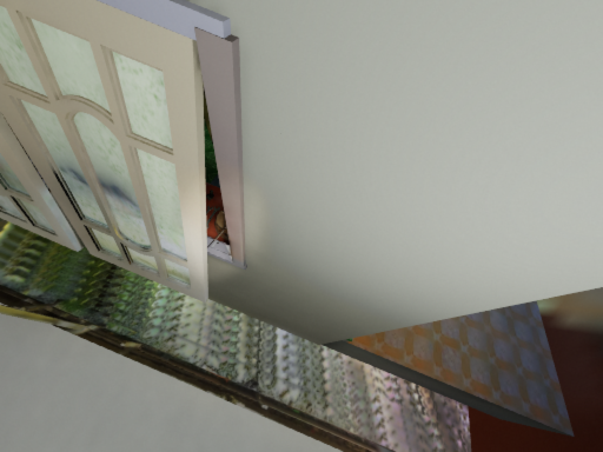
In camera coordinates, the spot at pixel x=263, y=161 has a depth of 55.4 centimeters.
The actual distance between the spot at pixel x=283, y=183 and the spot at pixel x=406, y=184 is close to 30.2 centimeters.
The camera depth at the spot at pixel x=405, y=135 is 39.0 centimeters.
Judging by eye, the spot at pixel x=280, y=20 is 32.0 centimeters from the camera.
Depth-wise, of the spot at pixel x=406, y=184 and the spot at pixel x=283, y=183, the nearer is the spot at pixel x=406, y=184.
The camera is separated from the spot at pixel x=531, y=248 by 49.3 centimeters.
The z-distance from the camera to the spot at pixel x=370, y=164 is 45.8 centimeters.
